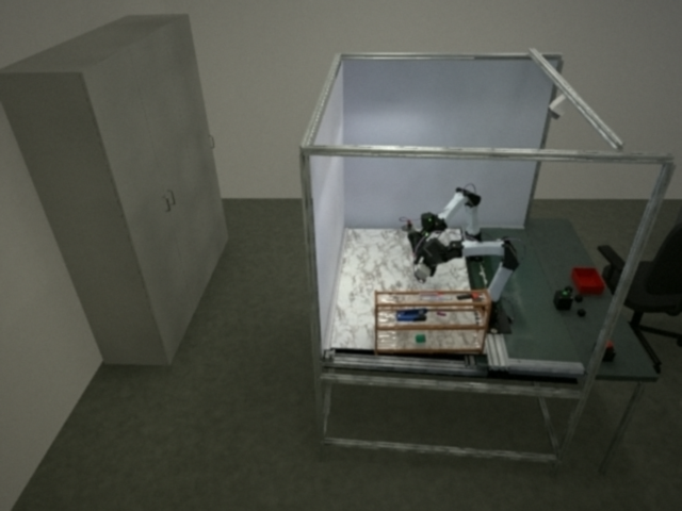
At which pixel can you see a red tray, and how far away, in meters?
(589, 283), 2.771 meters

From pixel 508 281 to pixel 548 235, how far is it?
56.6 centimetres

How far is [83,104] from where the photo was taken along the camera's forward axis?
249.2 cm

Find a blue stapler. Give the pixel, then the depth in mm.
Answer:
(404, 317), 2307 mm

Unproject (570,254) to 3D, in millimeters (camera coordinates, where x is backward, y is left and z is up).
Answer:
(-2999, -1323, 3)

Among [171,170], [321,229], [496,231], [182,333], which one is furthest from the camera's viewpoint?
[182,333]

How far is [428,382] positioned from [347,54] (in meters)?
1.75

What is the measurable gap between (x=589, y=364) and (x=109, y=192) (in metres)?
2.49

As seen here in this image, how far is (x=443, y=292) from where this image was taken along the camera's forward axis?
2.28 meters

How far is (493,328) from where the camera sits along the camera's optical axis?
8.174ft

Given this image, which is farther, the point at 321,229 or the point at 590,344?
the point at 590,344

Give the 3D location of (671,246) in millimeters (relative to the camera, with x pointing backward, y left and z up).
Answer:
(-2757, -1753, 48)

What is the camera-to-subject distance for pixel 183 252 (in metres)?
3.68

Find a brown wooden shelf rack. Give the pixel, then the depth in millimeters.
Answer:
(468, 324), 2303 millimeters

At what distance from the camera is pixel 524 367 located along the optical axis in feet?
7.65

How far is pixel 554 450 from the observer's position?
2643 millimetres

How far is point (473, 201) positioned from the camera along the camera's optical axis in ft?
9.11

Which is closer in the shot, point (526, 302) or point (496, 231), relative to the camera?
point (526, 302)

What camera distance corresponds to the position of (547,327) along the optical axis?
251.2 centimetres

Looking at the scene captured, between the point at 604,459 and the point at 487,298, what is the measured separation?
1195 millimetres
